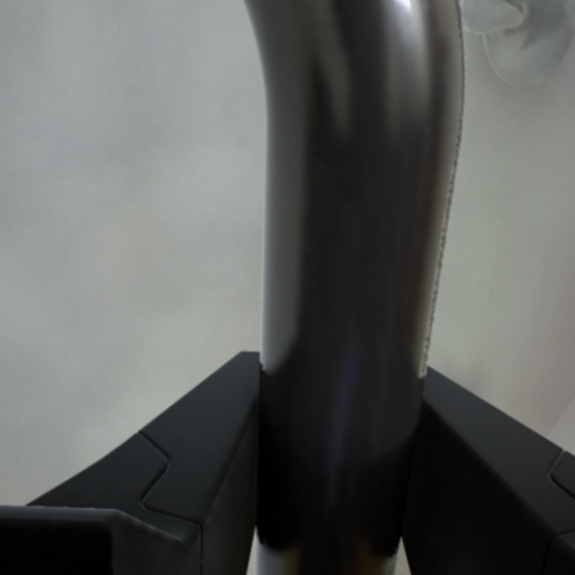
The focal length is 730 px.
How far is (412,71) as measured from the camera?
0.060m

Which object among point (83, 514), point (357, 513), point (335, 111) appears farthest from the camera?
point (357, 513)

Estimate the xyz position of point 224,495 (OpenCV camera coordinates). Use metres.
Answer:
(-0.006, 0.019, 0.067)

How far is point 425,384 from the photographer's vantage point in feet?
0.311

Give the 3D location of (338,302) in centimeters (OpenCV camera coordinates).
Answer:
(0.5, 0.1, 7.0)

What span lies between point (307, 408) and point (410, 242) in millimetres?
21

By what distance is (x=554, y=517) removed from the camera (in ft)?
0.201

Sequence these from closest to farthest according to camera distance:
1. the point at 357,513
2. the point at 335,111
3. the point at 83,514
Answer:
1. the point at 83,514
2. the point at 335,111
3. the point at 357,513

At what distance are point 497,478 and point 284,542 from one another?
0.030 meters

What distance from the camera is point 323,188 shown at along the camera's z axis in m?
0.065

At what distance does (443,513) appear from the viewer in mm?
81

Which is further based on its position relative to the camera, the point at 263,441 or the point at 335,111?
the point at 263,441

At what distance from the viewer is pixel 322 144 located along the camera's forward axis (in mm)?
63

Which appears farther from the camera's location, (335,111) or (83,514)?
(335,111)

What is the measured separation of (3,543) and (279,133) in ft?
0.142

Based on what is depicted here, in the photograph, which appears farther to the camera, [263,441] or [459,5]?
[263,441]

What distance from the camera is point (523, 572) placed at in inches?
2.47

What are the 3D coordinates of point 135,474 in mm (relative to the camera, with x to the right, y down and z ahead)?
(-13, 17, 65)

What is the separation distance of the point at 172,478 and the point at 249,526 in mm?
28

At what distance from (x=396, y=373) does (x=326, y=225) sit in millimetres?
18

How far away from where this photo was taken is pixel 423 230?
68mm

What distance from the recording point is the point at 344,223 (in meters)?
0.066
